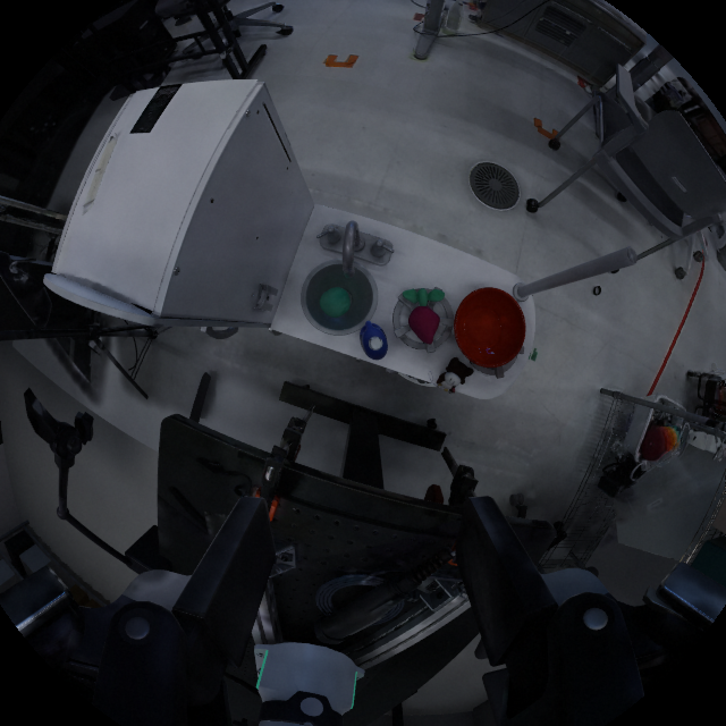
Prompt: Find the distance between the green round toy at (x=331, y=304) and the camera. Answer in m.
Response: 0.631 meters

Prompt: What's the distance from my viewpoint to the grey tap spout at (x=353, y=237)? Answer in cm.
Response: 45.5 centimeters

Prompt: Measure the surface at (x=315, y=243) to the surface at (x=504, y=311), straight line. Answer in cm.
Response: 42.9 centimeters

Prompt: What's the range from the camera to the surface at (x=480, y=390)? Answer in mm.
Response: 639 millimeters

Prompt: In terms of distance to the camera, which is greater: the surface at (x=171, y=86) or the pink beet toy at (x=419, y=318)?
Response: The pink beet toy at (x=419, y=318)

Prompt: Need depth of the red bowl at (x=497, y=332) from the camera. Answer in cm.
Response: 59.9 centimeters

